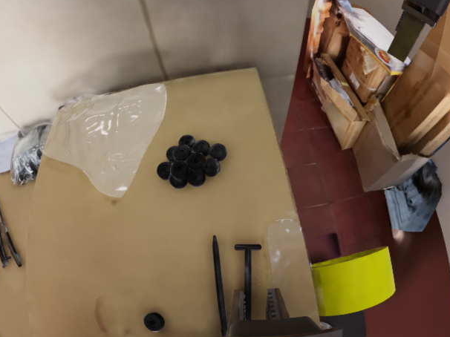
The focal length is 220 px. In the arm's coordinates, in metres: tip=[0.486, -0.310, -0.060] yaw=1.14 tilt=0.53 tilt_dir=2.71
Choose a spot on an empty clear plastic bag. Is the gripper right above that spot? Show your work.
Empty clear plastic bag: at (96, 131)
Going straight down, the gripper lands at: (254, 298)
Offset right in the picture ≈ -0.146 m
Offset up in the picture ≈ 0.129 m
Picture right, in the arm's axes = (cos(yaw), sin(yaw)) = (cos(1.14), sin(1.14)) = (0.418, 0.909)
Picture up, in the arm's axes = (-sin(yaw), cos(yaw)) = (-0.909, 0.418)
Move = offset right · picture right + offset up · picture up = -0.146 · (0.418, 0.909) + 0.129 · (-0.909, 0.418) = (-0.178, -0.079) m
Goal = tip + move = (0.486, -0.310) + (-0.178, -0.079) = (0.308, -0.389) m
Length of the move = √((-0.178)² + (-0.079)²) = 0.195 m
Lined up (within 0.02 m)? 0.195 ≥ 0.02, so no
